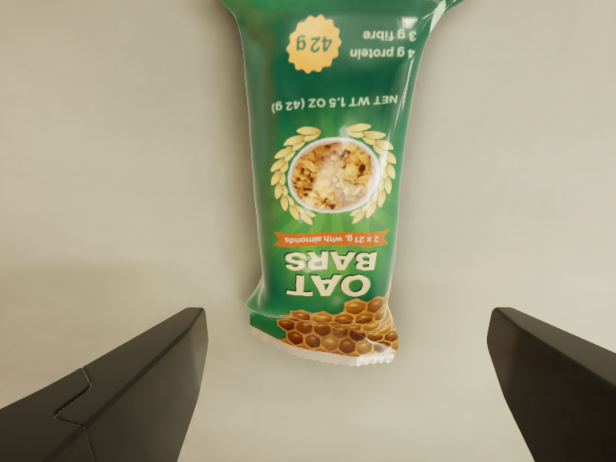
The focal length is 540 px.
Question: The surface at column 103, row 212 is how far from the camera (cm)? Digits only.
Answer: 17.9

Question: Could you tell me how far apart the surface at column 255, row 404 and the green bar at column 325, row 152 really are (cm)? Digits only.
Answer: 15.7

Question: What distance separates the surface at column 415, row 455 from the surface at column 230, row 38 (cm)? Digits only.
Answer: 21.8

Question: the surface at column 230, row 38 further from lens than the surface at column 38, row 396
Answer yes or no.
Answer: Yes

Question: Could you estimate how far the green bar at column 325, row 152 is from the camera (cm)? Digits only.
Answer: 12.8

Question: The surface at column 255, row 404 is how far from the camera (cm)? Digits only.
Answer: 24.8

Question: the camera and the surface at column 12, row 415 more than 3.4 centimeters apart? Answer yes or no.
Answer: Yes

Question: Estimate the distance that separates the surface at column 580, row 272 and the surface at column 103, row 212. (Unit: cm) Digits only.
Answer: 16.1

